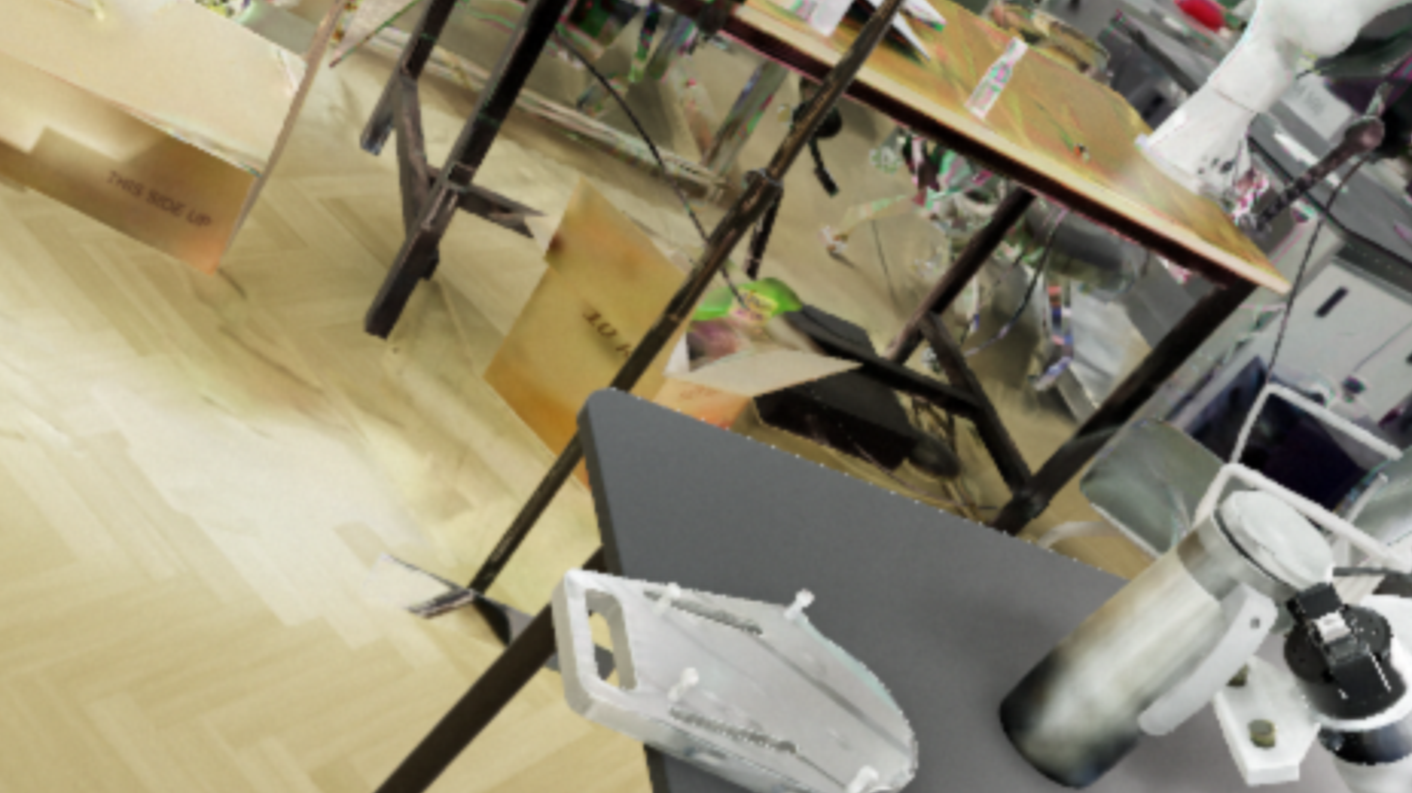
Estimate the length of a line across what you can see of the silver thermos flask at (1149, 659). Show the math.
Real span ≈ 10.4 cm
Edges: (1103, 607), (1195, 711)
Apparent span = sqrt((1195 - 1103)^2 + (711 - 607)^2) = 139 px
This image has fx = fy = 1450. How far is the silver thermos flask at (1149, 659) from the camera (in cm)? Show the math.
Depth = focal length * real span / apparent span = 1450 * 10.4 / 139 = 108.5 cm
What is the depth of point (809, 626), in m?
1.077
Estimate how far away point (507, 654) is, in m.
1.408
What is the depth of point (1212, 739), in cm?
130.2
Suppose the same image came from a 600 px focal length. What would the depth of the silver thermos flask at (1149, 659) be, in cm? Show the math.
Depth = focal length * real span / apparent span = 600 * 10.4 / 139 = 44.9 cm
